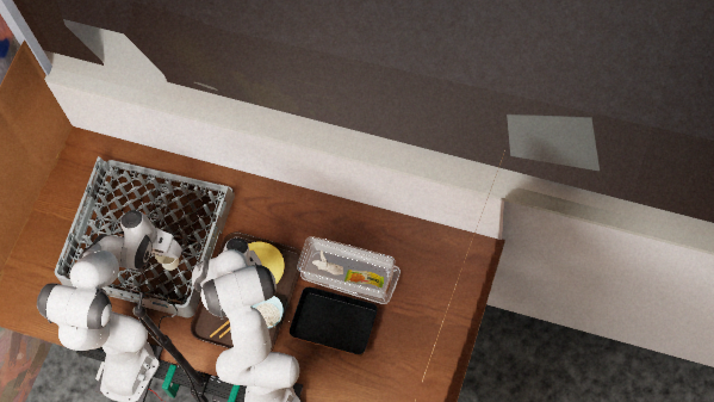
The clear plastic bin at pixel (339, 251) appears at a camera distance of 4.5 m.
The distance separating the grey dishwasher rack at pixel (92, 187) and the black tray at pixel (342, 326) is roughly 1.0 m.
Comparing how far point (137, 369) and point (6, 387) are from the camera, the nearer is point (137, 369).
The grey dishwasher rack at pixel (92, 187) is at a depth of 4.6 m.
